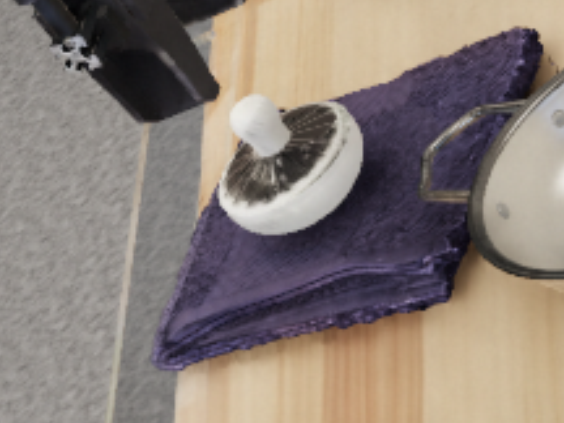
What depth does the camera see the spot at 19,22 at (meters)? Return JSON.
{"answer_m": 2.55}

What distance is the spot at 95,382 from the camera at (meters)? Return JSON.
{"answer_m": 2.02}

Depth to the spot at 77,210, please. In meters, please. Return JSON.
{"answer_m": 2.22}

